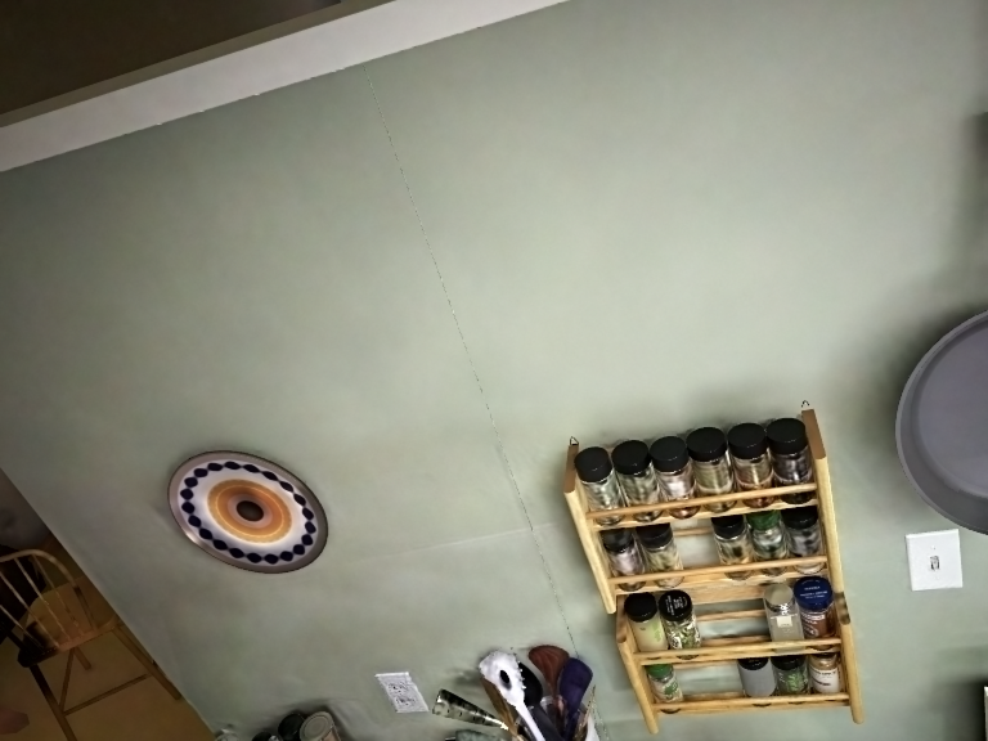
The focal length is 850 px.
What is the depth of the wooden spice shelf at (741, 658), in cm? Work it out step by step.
Physical span ≈ 32.0 cm
Endpoints: (625, 664), (855, 653)
Apparent span = √((855 − 625)² + (664 − 653)²) = 230 px
Distance from the camera = focal length × physical span ÷ apparent span = 850 × 32.0 ÷ 230 = 118.3 cm
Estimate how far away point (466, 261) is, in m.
1.028
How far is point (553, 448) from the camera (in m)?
1.173
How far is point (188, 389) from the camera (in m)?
1.219
